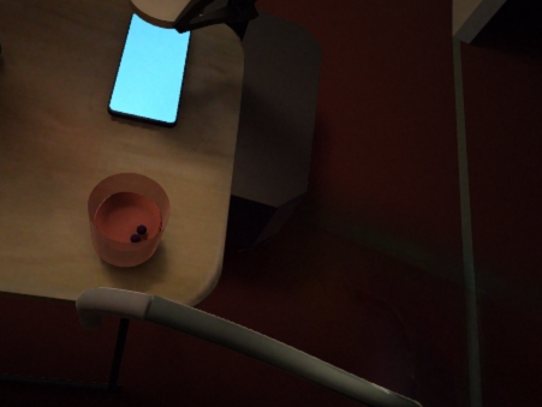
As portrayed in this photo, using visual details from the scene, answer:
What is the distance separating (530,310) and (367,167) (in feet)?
2.116

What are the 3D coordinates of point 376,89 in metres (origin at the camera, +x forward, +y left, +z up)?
(1.705, -0.374, 0.404)

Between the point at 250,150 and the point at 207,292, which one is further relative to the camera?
the point at 250,150

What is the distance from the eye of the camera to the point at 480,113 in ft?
5.977

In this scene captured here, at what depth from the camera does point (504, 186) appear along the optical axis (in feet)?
5.467

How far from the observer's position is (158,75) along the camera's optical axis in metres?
0.548

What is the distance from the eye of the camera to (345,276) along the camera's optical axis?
4.262ft

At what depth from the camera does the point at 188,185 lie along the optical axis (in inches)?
19.76

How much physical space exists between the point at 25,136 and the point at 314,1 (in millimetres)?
1588

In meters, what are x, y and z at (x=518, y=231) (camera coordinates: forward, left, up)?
(1.584, -0.813, -0.091)

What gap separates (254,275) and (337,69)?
0.853 m

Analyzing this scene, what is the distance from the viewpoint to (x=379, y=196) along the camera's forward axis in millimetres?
1472

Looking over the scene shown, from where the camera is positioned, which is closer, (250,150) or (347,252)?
(250,150)

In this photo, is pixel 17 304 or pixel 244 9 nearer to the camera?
pixel 244 9

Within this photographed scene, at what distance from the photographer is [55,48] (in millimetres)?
533

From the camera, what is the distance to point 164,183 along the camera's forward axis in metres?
0.494

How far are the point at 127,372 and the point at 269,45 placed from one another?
86.7 cm
